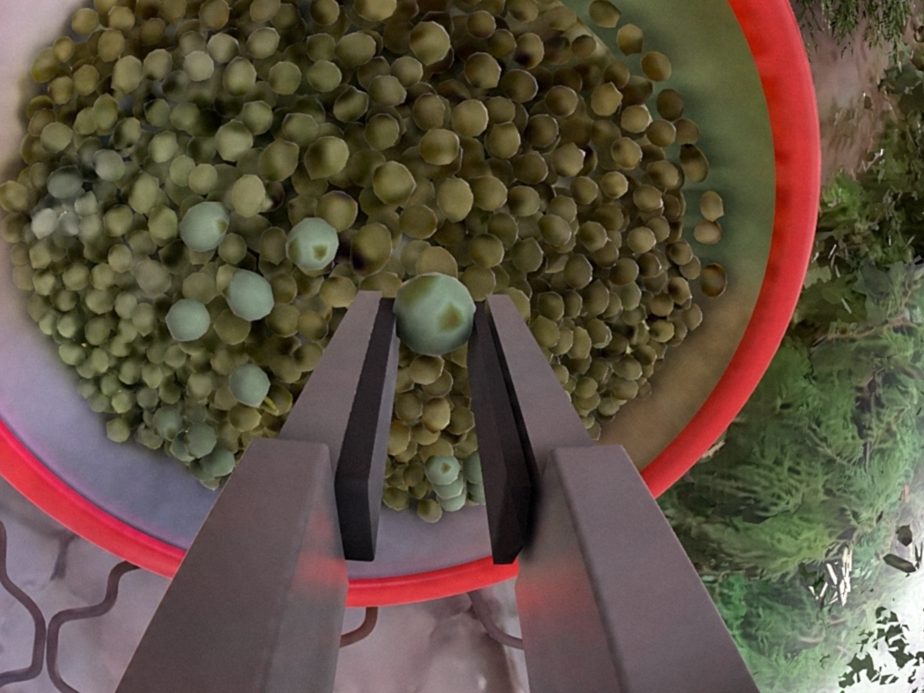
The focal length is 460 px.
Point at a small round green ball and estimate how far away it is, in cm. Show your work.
Position in the image: (444, 313)
Endpoints: (425, 354), (441, 273)
Apparent span = sqrt((441 - 425)**2 + (354 - 273)**2) = 83 px
Physical span ~ 1.3 cm
Distance from the camera = focal length * physical span / apparent span = 460 * 1.3 / 83 = 7.2 cm
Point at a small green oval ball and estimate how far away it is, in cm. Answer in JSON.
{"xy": [243, 382], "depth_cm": 13.6}
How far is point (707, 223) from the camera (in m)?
0.151
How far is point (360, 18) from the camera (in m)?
0.121
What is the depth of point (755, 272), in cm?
14.9
